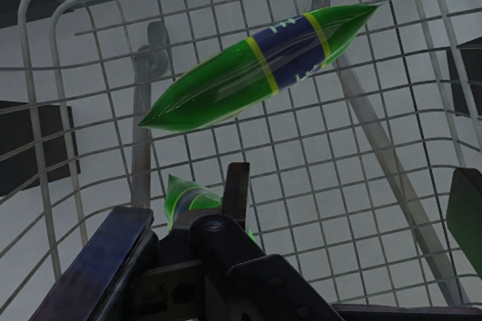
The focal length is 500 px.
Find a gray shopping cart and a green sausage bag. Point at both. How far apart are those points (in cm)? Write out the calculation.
Gray shopping cart: pixel (159, 61), depth ≈ 72.2 cm
Green sausage bag: pixel (215, 88), depth ≈ 32.5 cm
Offset in the image plane ≈ 13.4 cm
Depth offset = 72.2 − 32.5 = 39.7 cm
Distance = √(offset in the image plane² + depth offset²) = √(13.4² + 39.7²) = 41.9 cm
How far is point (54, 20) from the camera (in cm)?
40.1
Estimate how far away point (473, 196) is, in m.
0.145
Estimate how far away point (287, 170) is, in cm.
44.5
